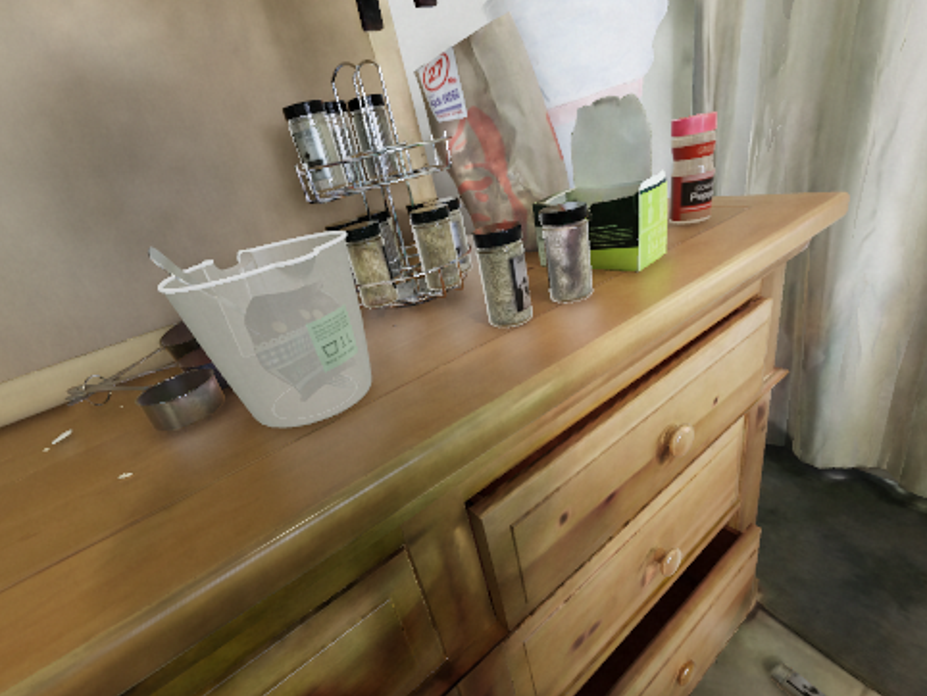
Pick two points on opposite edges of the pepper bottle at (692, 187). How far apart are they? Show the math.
Actual size ≈ 10.9 cm
Edge pixels: (692, 135), (692, 223)
Size in the image = 223 − 135 = 88 px
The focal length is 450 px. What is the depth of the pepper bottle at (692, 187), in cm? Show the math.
Distance = focal length × actual size ÷ size in the image = 450 × 10.9 ÷ 88 = 55.7 cm
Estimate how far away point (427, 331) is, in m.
0.461
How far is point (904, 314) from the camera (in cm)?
97.5
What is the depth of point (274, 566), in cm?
24.1
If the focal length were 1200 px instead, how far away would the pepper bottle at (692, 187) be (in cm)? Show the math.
Distance = focal length × actual size ÷ size in the image = 1200 × 10.9 ÷ 88 = 148.6 cm
